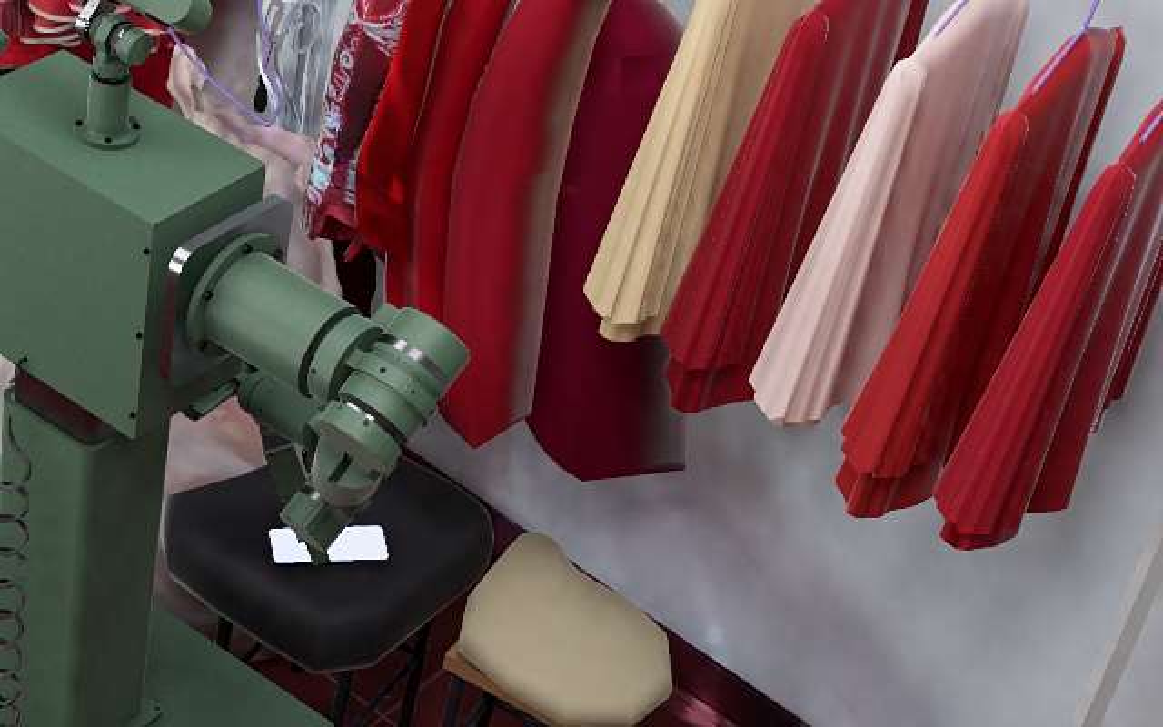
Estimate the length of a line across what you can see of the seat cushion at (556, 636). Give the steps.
Actual size ≈ 30.1 cm
Endpoints: (483, 579), (650, 710)
Size in pixels = √((650 − 483)² + (710 − 579)²) = 212 px
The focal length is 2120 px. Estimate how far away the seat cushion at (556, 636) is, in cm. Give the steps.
Distance = focal length × actual size ÷ size in pixels = 2120 × 30.1 ÷ 212 = 301.0 cm
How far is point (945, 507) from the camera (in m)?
2.450
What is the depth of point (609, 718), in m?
2.838
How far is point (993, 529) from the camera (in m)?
2.481
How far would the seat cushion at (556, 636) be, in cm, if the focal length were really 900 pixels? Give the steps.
Distance = focal length × actual size ÷ size in pixels = 900 × 30.1 ÷ 212 = 127.8 cm
